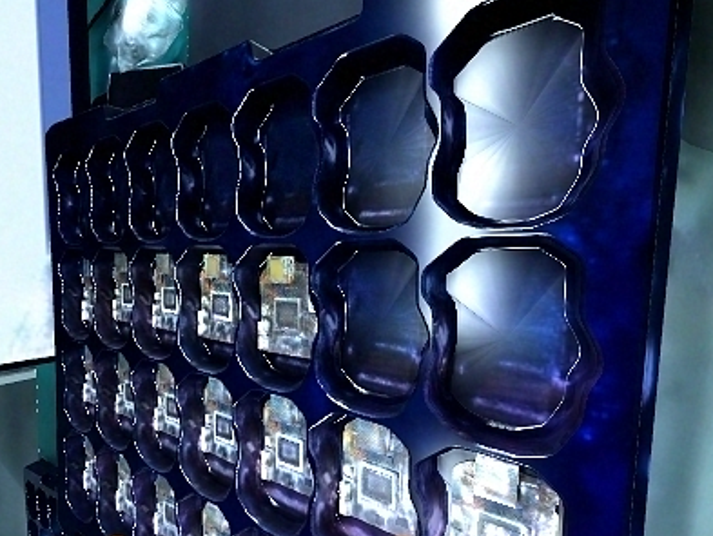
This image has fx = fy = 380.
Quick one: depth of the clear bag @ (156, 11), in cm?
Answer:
41.9 cm
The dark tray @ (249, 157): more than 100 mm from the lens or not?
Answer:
yes
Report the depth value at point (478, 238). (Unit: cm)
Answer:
15.1 cm
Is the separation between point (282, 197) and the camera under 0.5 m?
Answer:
yes
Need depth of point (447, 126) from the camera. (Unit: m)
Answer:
0.157 m
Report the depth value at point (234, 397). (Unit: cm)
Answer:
20.4 cm
